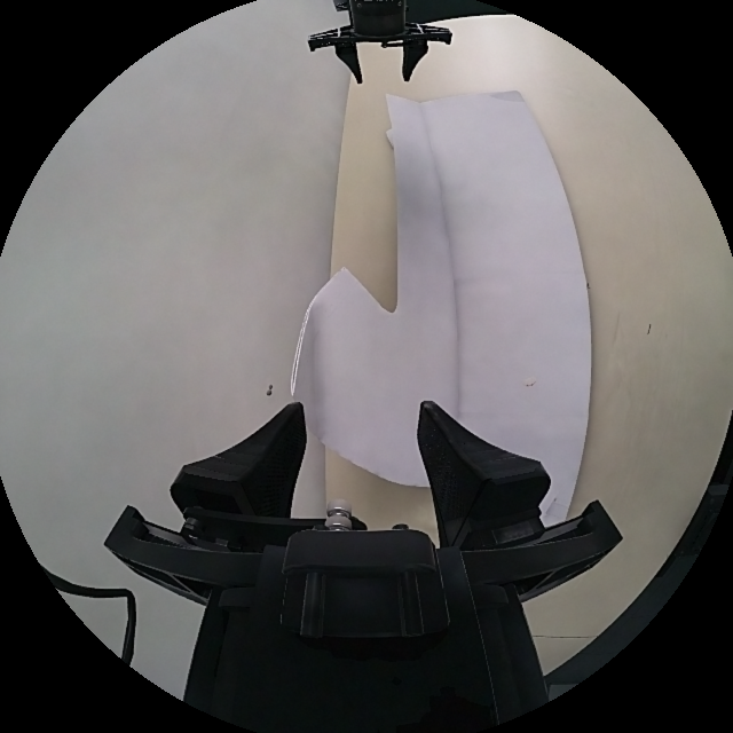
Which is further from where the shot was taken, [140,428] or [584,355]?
[584,355]

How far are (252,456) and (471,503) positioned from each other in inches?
2.57

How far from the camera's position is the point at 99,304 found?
0.446 feet

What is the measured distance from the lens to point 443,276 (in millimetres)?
301

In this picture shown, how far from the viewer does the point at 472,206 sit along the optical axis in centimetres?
27.8

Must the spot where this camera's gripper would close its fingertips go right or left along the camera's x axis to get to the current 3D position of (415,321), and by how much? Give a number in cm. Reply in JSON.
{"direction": "right", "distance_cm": 5.8}

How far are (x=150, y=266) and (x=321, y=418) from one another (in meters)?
0.23

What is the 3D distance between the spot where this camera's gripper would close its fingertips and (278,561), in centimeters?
9.5

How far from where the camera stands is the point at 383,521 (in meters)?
0.41

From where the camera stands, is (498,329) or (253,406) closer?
(498,329)

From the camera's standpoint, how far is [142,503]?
0.576ft

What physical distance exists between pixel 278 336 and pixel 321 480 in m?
0.28

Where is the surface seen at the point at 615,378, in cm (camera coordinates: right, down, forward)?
(30.7, 1.5, 22.1)

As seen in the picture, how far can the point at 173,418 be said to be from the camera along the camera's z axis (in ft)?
0.71

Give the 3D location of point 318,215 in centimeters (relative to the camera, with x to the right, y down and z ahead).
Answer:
(-7.5, -23.8, 36.5)

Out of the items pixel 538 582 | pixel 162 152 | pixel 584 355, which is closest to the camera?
pixel 538 582

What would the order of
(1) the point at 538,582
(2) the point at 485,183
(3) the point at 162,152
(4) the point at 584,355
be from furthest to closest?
(2) the point at 485,183 → (4) the point at 584,355 → (3) the point at 162,152 → (1) the point at 538,582

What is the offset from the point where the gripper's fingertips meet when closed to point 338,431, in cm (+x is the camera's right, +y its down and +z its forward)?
(-2.8, 4.4, 15.1)

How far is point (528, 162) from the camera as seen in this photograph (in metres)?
0.23

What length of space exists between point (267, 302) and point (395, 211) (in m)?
0.23

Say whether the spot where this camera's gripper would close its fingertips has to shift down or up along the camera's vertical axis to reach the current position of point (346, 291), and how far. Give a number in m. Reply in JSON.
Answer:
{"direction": "up", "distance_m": 0.105}

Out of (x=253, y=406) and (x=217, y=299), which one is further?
(x=253, y=406)

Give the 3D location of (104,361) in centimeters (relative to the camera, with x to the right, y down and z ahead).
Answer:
(-22.7, -0.4, 14.8)

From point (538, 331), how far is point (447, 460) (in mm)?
256

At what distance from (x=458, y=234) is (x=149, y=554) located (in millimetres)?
377

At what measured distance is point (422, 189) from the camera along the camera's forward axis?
0.28 meters

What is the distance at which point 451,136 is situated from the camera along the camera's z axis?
0.27m
